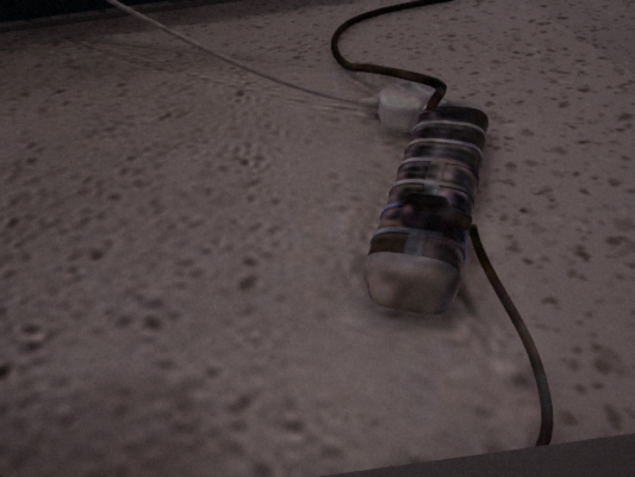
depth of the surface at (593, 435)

About 29.4 centimetres.

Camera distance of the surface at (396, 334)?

About 35.9 centimetres.

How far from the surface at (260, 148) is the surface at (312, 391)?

About 31.0 centimetres.

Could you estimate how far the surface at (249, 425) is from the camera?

About 31.7 centimetres.

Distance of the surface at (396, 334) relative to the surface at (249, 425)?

About 11.4 centimetres.

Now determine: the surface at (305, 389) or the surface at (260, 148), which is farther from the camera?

The surface at (260, 148).

